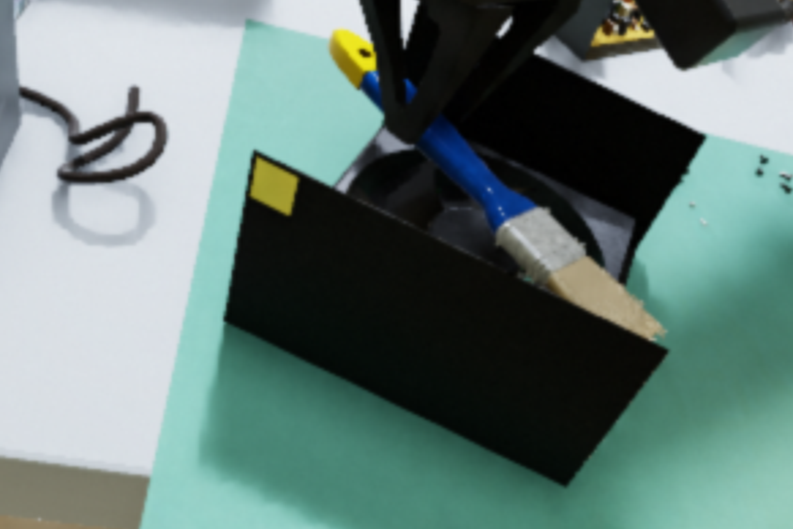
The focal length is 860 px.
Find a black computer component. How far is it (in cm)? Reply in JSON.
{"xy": [551, 364], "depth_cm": 27.7}
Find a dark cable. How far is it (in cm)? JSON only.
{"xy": [80, 178], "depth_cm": 32.1}
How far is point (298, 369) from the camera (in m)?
0.31
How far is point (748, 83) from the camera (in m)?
0.60
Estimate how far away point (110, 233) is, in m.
0.33
